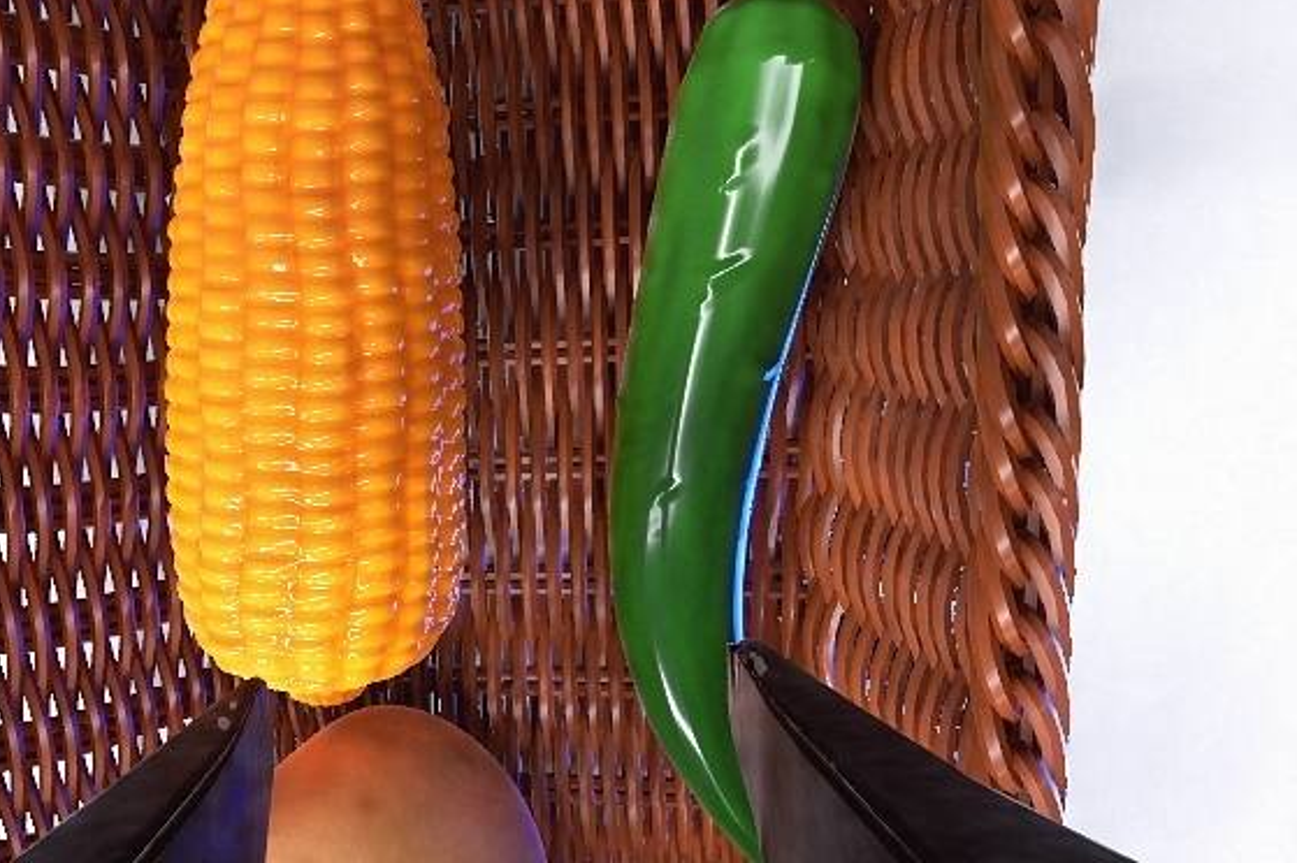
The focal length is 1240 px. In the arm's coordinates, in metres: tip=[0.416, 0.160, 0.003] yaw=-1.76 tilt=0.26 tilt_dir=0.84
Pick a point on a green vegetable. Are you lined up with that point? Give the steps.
Green vegetable: pixel (741, 233)
Going straight down, the gripper lands at: (613, 491)
Gap right in the image: about 0.024 m
Gap up in the image: about 0.044 m
Image right, in the arm's axes = (cos(yaw), sin(yaw)) = (cos(-1.76), sin(-1.76)) = (-0.188, -0.982)
Image up, in the arm's axes = (-sin(yaw), cos(yaw)) = (0.982, -0.188)
Move = gap right * image right + gap up * image up = 0.024 * (-0.188, -0.982) + 0.044 * (0.982, -0.188) = (0.039, -0.032) m
New position = tip + move = (0.416, 0.160) + (0.039, -0.032) = (0.455, 0.128) m
Distance to move = sqrt(0.039^2 + (-0.032)^2) = 0.050 m
Lined up (within 0.02 m)? 0.050 >= 0.02, so no
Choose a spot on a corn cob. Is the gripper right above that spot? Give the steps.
Corn cob: pixel (337, 439)
Going straight down, the gripper lands at: (613, 491)
Gap right in the image: about -0.039 m
Gap up in the image: about 0.016 m
Image right, in the arm's axes = (cos(yaw), sin(yaw)) = (cos(-1.76), sin(-1.76)) = (-0.188, -0.982)
Image up, in the arm's axes = (-sin(yaw), cos(yaw)) = (0.982, -0.188)
Move = gap right * image right + gap up * image up = -0.039 * (-0.188, -0.982) + 0.016 * (0.982, -0.188) = (0.023, 0.035) m
New position = tip + move = (0.416, 0.160) + (0.023, 0.035) = (0.439, 0.195) m
Distance to move = sqrt(0.023^2 + 0.035^2) = 0.042 m
Lined up (within 0.02 m)? 0.042 >= 0.02, so no
